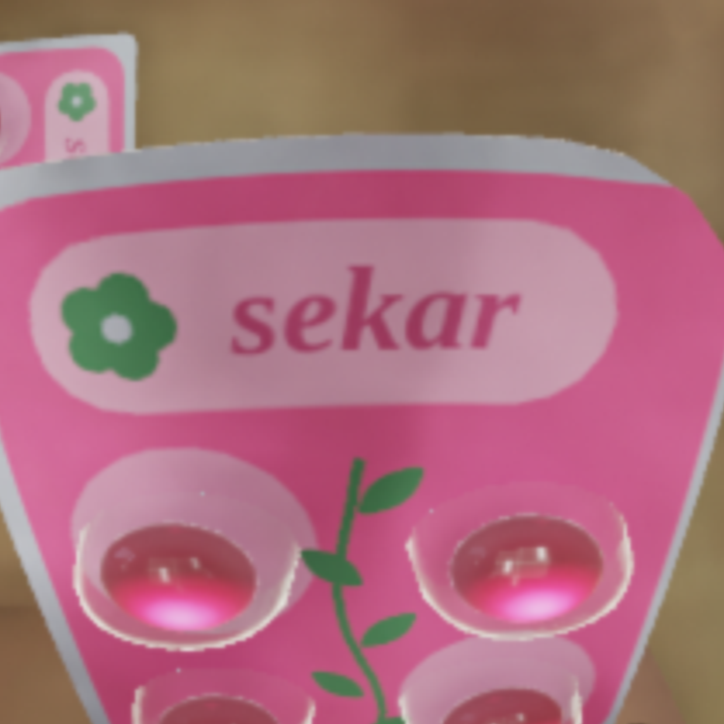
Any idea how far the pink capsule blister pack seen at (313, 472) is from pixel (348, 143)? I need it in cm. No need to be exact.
around 3 cm
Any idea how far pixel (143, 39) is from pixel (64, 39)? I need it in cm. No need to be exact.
around 2 cm
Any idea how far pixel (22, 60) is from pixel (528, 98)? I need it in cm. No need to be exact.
around 13 cm
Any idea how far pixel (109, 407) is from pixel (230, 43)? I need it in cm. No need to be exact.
around 14 cm
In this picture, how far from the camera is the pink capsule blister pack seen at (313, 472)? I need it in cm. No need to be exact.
around 7 cm
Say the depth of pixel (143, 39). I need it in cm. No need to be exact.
around 17 cm
